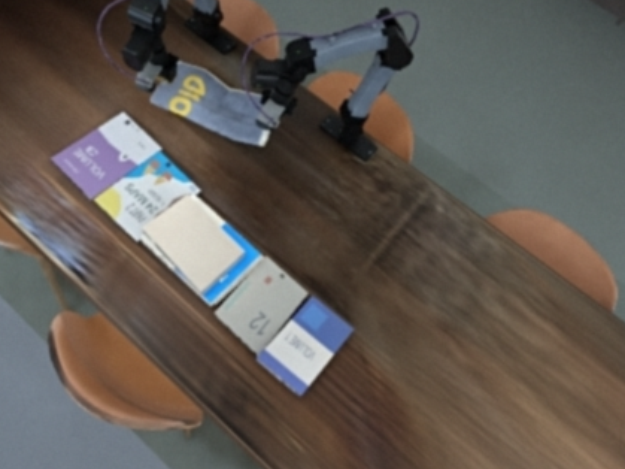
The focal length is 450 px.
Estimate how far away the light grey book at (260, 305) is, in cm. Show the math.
Real span ≈ 21.5 cm
Opposite edges: (235, 334), (289, 275)
Span in pixels = √((289 - 235)² + (334 - 275)²) = 80 px
Distance = focal length × real span / span in pixels = 450 × 21.5 / 80 = 120.9 cm
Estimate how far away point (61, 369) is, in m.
1.042
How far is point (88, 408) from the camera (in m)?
1.015
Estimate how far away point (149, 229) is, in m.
1.160
